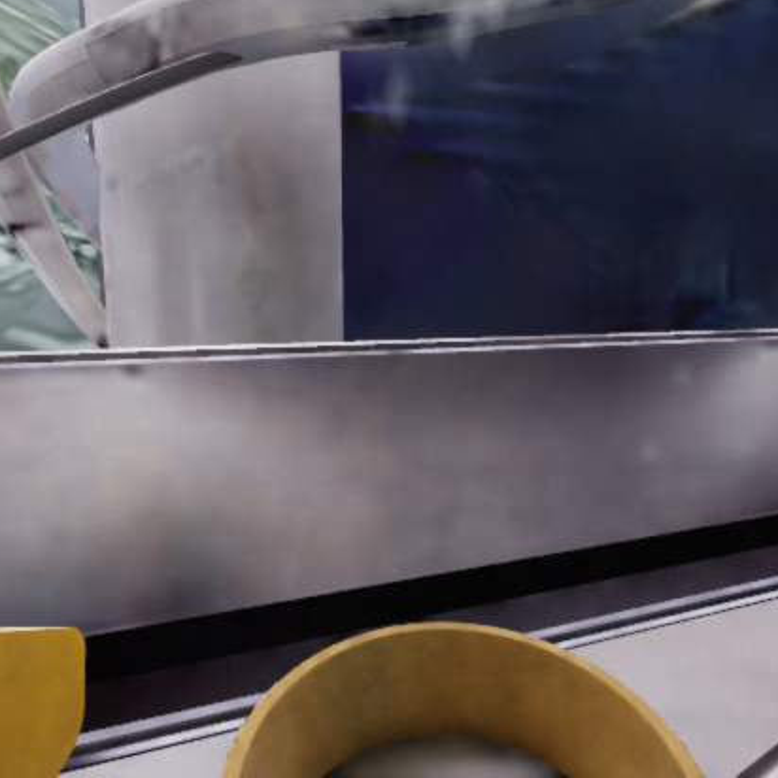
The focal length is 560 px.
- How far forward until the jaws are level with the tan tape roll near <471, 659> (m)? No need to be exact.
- 0.04 metres.
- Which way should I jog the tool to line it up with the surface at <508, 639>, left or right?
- Right.
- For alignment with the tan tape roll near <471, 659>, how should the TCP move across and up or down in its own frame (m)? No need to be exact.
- 0.01 metres right, 0.02 metres down.
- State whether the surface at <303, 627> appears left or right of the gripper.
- Left.
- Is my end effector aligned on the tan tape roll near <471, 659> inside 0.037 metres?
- Yep.
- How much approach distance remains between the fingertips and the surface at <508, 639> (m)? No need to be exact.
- 0.04 metres.
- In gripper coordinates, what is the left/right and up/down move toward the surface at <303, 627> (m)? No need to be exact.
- 0.03 metres left, 0.04 metres down.
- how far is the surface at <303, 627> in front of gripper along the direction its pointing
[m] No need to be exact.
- 0.09 metres.
